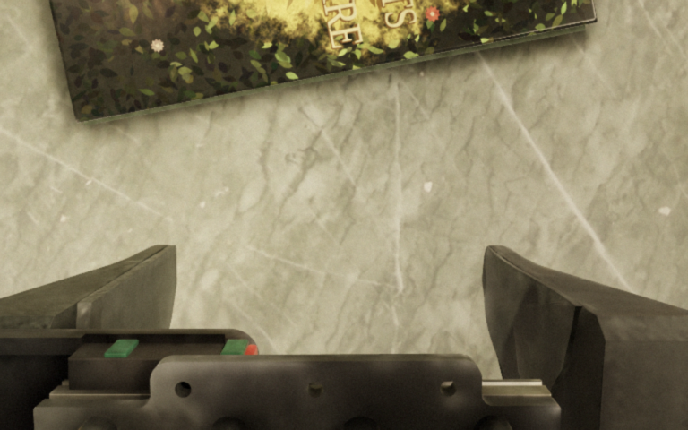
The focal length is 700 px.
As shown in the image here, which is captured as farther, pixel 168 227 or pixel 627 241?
pixel 627 241

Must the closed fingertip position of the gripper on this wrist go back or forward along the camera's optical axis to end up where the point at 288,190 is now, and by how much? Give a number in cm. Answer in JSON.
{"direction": "forward", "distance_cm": 9.5}

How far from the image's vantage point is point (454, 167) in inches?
11.98

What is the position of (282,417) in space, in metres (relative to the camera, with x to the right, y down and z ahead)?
(-0.009, 0.031, 0.107)

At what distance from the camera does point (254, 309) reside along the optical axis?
0.977ft

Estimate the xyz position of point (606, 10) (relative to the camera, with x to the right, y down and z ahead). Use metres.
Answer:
(0.115, -0.090, 0.309)

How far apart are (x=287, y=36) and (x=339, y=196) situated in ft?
0.229

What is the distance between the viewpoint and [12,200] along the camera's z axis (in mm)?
286

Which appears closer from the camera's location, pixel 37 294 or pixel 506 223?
pixel 37 294

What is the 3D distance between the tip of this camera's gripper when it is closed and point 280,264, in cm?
9.8

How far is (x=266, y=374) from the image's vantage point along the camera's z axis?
0.106m

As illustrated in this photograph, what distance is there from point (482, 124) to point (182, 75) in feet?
0.420

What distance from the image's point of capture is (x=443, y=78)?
302 millimetres

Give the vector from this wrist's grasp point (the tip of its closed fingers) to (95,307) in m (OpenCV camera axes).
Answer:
(-0.047, -0.004, -0.060)

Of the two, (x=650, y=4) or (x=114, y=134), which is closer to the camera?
(x=114, y=134)

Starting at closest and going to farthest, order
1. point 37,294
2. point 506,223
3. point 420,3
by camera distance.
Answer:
1. point 37,294
2. point 420,3
3. point 506,223

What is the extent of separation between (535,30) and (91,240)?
203mm

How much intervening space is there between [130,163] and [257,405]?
205mm

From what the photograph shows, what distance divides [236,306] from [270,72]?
0.324 ft

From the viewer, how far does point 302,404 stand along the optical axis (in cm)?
10.7

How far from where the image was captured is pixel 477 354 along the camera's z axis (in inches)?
12.14

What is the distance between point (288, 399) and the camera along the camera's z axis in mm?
107

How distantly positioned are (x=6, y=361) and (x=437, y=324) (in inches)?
8.35

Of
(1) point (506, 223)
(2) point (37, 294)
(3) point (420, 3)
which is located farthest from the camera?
(1) point (506, 223)

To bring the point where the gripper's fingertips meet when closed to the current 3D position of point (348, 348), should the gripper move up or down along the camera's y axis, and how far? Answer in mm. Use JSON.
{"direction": "down", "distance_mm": 35}

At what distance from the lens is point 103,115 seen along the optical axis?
27.4cm

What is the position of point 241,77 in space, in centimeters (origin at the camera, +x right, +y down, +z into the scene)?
(-4.1, -5.5, 28.0)
